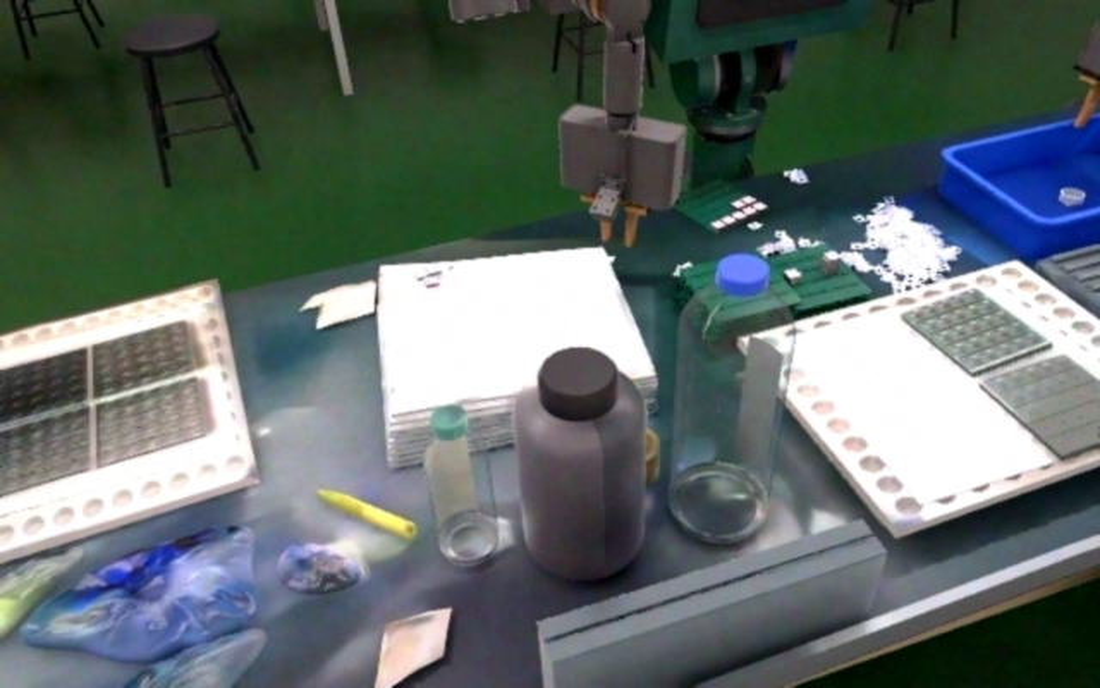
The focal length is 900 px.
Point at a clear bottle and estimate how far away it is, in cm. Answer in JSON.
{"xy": [717, 325], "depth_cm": 73.5}
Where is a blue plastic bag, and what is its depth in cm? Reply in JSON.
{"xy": [133, 616], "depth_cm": 82.2}
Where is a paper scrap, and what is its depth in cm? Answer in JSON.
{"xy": [363, 298], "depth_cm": 121.7}
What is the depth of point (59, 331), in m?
1.191
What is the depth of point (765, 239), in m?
1.291
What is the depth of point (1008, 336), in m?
1.028
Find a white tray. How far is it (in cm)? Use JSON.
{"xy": [153, 473], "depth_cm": 98.0}
